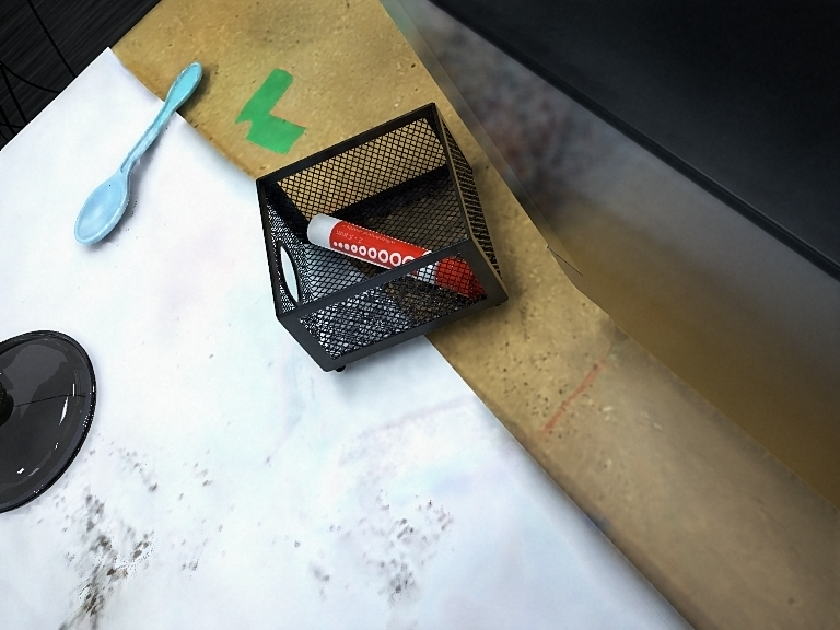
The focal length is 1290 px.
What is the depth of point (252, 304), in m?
0.765
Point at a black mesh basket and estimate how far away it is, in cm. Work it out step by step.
Pixel: (461, 166)
Edges: (271, 284), (478, 198)
Span in pixels = √((478 − 271)² + (284 − 198)²) = 224 px
Actual span ≈ 12.2 cm
Distance = focal length × actual span ÷ span in pixels = 1290 × 12.2 ÷ 224 = 70.3 cm
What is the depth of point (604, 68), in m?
0.352
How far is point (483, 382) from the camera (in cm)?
67.2
